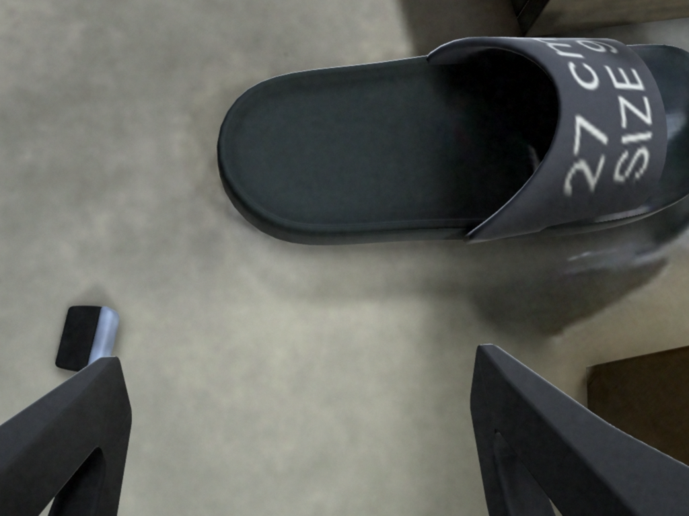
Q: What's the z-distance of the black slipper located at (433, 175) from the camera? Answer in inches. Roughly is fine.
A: About 13 in from the camera.
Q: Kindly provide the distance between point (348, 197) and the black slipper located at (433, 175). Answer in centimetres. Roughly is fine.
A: Around 4 cm.
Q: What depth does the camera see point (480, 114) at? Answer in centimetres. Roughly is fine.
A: It's roughly 33 cm from the lens.
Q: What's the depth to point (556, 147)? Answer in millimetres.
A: Approximately 279 mm.
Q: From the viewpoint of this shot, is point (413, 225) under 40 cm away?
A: yep
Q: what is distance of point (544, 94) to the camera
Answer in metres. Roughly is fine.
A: That's 0.34 m.
